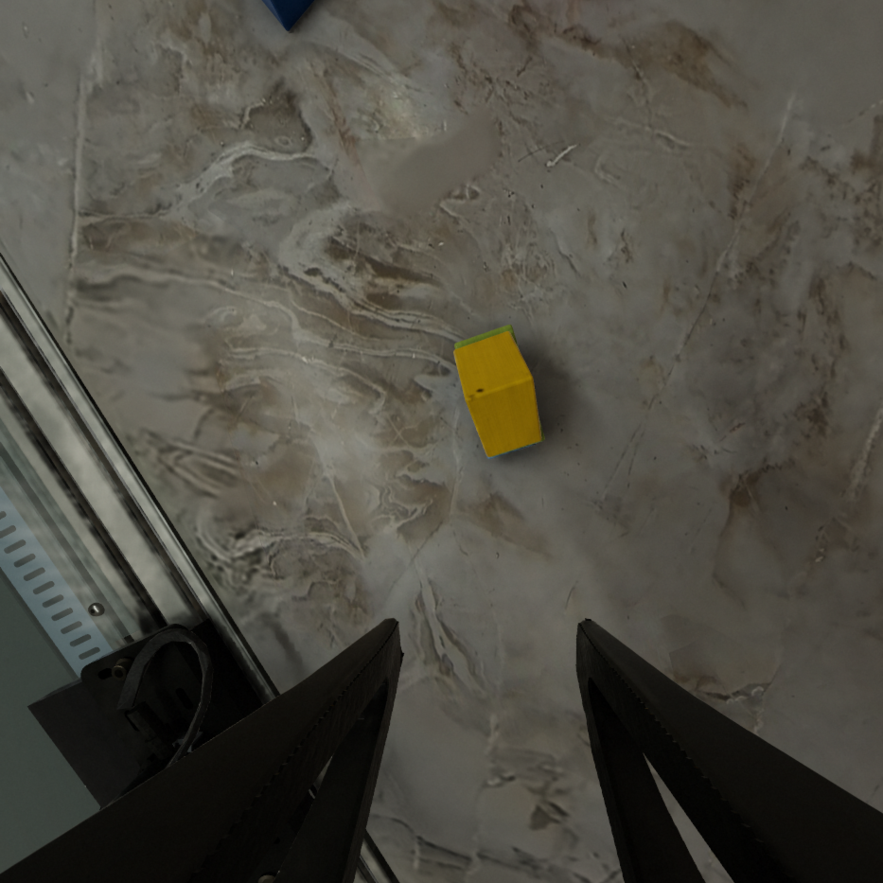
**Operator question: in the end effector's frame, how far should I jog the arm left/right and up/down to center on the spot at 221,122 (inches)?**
Left by 5.6 in; up by 8.0 in.

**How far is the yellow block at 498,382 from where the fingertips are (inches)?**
3.5 in.

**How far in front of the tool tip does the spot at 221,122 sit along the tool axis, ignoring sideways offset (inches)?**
5.4 in.

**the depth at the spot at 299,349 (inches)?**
7.1 in.

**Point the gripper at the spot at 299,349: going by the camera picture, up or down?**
Up.

